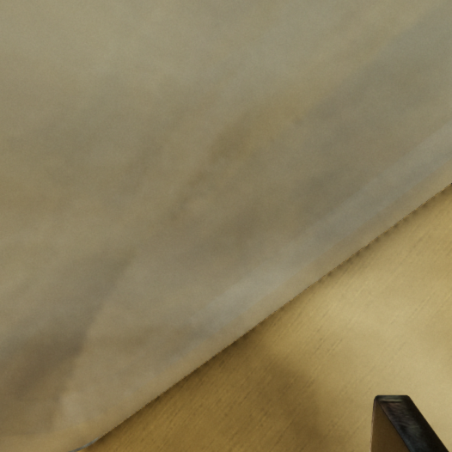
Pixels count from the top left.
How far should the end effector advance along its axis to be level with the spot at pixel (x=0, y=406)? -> 61 mm
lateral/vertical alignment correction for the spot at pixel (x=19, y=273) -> 38 mm to the left, 25 mm up
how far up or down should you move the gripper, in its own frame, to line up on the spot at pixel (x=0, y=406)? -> 34 mm down
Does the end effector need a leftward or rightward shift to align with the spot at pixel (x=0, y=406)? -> left
